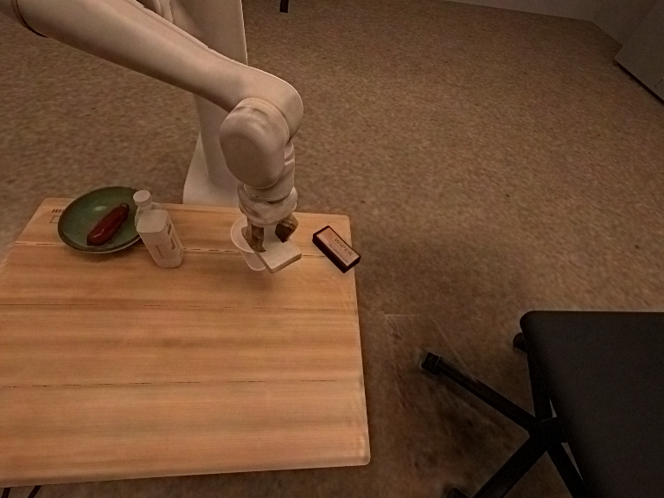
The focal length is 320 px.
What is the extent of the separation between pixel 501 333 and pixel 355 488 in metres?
0.789

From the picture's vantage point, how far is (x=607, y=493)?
1.916ft

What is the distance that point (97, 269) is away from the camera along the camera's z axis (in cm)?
74.2

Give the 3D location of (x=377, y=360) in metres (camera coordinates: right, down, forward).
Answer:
(0.163, 0.399, 1.159)

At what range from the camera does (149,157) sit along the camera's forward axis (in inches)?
63.58

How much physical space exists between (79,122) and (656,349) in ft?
8.106

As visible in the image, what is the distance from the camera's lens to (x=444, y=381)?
45.03 inches

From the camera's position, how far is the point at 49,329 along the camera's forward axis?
652 mm

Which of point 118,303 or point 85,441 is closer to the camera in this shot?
point 85,441

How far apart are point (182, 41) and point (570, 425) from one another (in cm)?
94.2

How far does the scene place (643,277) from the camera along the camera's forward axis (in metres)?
1.561

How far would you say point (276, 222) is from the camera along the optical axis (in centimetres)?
53.6

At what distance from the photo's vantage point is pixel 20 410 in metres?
0.568

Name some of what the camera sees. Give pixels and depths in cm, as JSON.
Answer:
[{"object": "white bottle", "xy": [154, 233], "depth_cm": 65.4}, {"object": "red pepper", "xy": [97, 234], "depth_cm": 74.2}]

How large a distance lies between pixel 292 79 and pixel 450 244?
5.233 feet

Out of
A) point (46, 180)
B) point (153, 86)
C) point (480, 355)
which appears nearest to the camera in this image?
point (480, 355)

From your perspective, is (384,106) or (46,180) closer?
(46,180)

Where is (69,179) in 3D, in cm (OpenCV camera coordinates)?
(-119.5, -31.7, 147.0)
